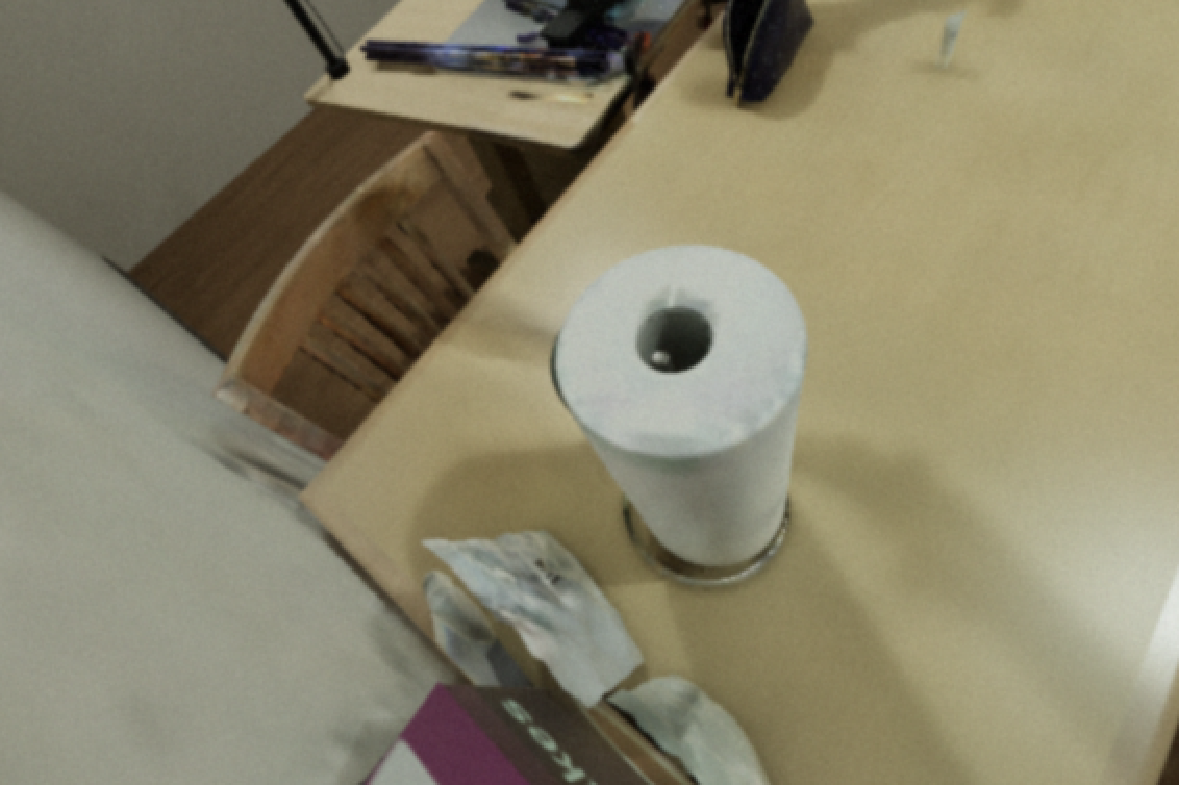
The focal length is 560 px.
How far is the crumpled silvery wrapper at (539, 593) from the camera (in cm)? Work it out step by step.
Actual size ≈ 14.8 cm
Edge pixels: (487, 539), (623, 678)
Apparent size = √((623 - 487)² + (678 - 539)²) = 194 px
Distance from the camera = focal length × actual size / apparent size = 560 × 14.8 / 194 = 42.7 cm
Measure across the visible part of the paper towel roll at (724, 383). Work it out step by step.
Actual size ≈ 12.8 cm
Edge pixels: (604, 464), (805, 329)
Apparent size = √((805 - 604)² + (464 - 329)²) = 242 px
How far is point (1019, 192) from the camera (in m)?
0.607
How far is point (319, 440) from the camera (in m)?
0.767
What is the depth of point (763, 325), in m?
0.291
